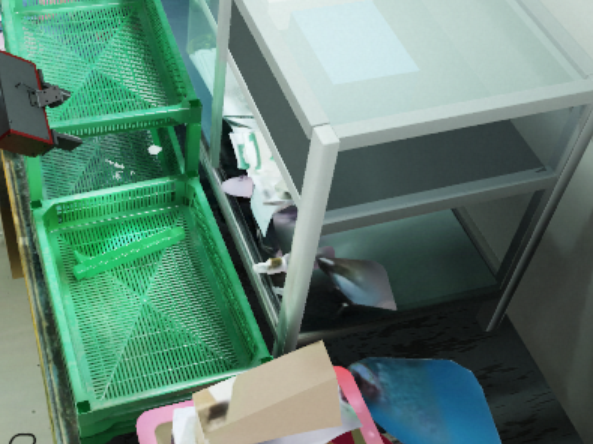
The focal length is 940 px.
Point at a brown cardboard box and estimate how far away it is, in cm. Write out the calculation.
Pixel: (284, 390)
Opposite edges: (198, 420), (337, 381)
Span in pixels = sqrt((337 - 198)^2 + (420 - 381)^2) = 144 px
True span ≈ 19.6 cm
Distance = focal length * true span / span in pixels = 940 * 19.6 / 144 = 127.9 cm
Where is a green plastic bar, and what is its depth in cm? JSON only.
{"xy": [158, 240], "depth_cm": 159.1}
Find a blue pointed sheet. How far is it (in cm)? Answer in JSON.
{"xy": [458, 422], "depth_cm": 135.0}
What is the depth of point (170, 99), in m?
1.642
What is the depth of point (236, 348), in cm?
144.9
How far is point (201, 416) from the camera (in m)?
1.199
